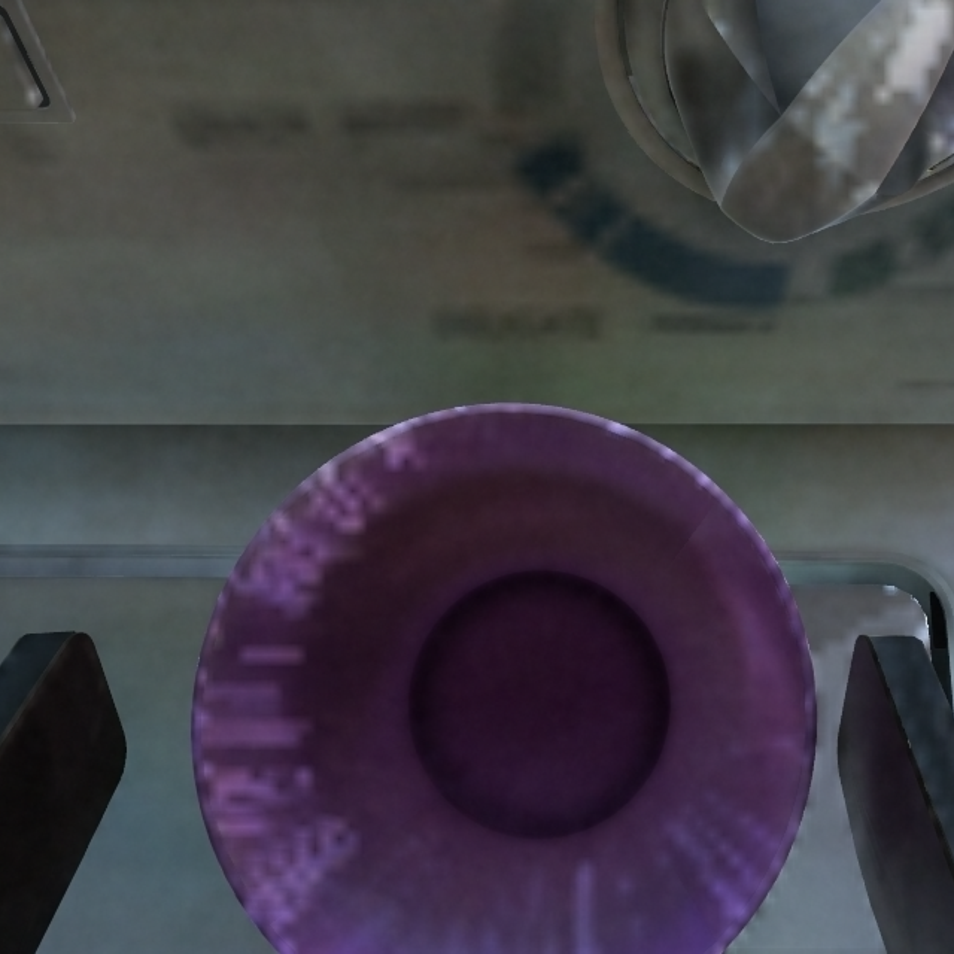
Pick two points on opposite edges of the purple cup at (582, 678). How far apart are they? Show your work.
Real span ≈ 7.7 cm
Endpoints: (195, 678), (813, 678)
Apparent span = 813 − 195 = 618 px
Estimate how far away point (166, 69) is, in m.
0.140
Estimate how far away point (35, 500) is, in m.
0.230
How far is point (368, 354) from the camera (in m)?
0.192
